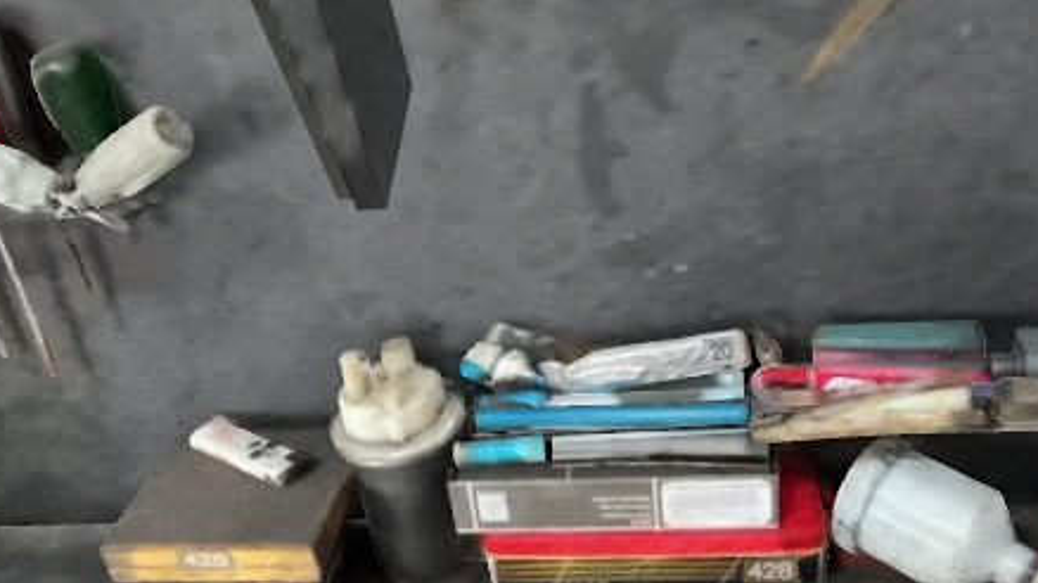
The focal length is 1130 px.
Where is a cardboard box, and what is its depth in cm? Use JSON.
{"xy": [214, 541], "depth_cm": 53.9}
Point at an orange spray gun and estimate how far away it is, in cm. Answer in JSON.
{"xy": [911, 520], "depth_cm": 52.1}
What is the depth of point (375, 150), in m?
0.139
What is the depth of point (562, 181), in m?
0.513
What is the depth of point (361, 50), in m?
0.133
